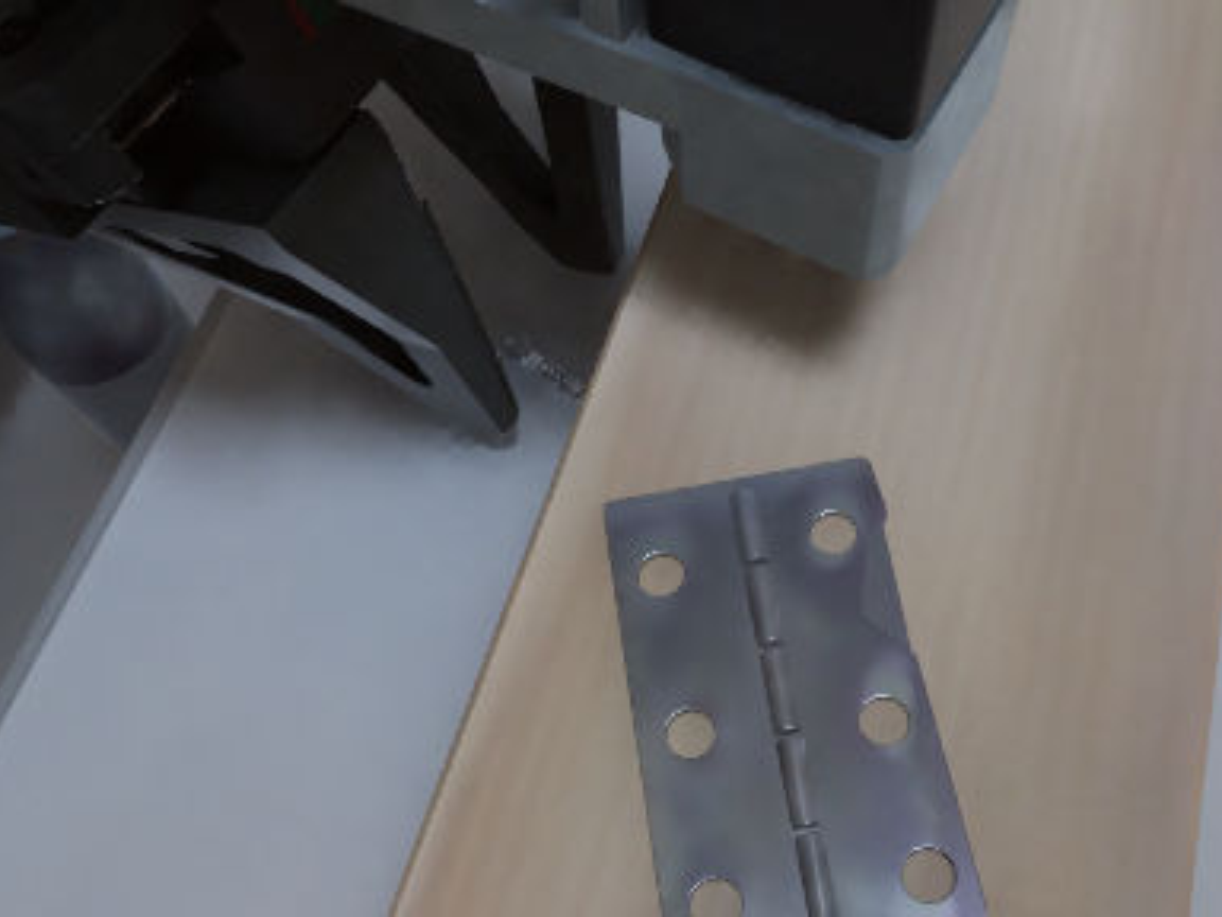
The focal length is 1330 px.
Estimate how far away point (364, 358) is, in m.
0.222
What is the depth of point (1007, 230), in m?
0.176
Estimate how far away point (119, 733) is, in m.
0.217
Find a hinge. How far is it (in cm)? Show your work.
Location: (762, 686)
Opposite edges: (636, 733), (925, 685)
Span in the image = √((925 − 636)² + (733 − 685)²) = 293 px
True span ≈ 3.2 cm
Depth = focal length × true span ÷ span in the image = 1330 × 3.2 ÷ 293 = 14.5 cm
